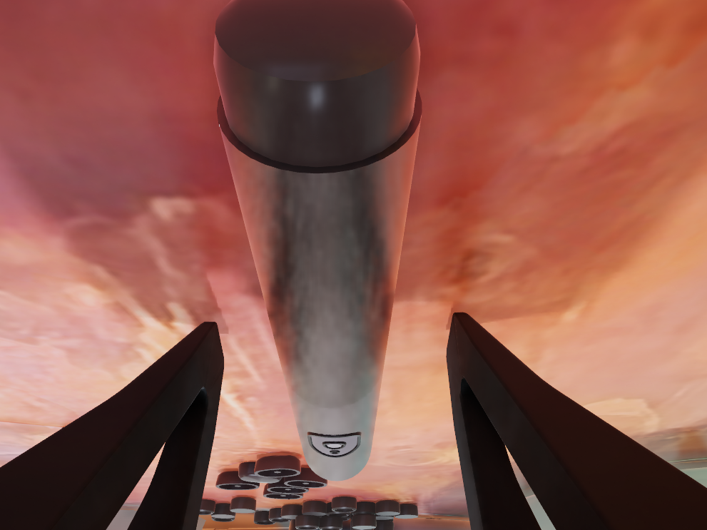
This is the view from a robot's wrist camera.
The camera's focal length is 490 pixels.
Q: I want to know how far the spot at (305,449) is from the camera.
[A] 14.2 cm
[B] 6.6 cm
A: A
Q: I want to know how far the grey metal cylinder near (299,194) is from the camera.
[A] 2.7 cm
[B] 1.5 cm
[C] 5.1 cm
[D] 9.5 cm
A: C
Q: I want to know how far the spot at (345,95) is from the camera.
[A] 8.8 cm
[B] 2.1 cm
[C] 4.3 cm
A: C
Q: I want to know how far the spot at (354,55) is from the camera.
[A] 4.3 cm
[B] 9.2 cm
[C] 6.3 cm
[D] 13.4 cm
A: A
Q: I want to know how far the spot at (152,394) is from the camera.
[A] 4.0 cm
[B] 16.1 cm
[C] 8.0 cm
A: C
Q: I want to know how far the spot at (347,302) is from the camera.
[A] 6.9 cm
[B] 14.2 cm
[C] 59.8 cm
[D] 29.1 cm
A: A
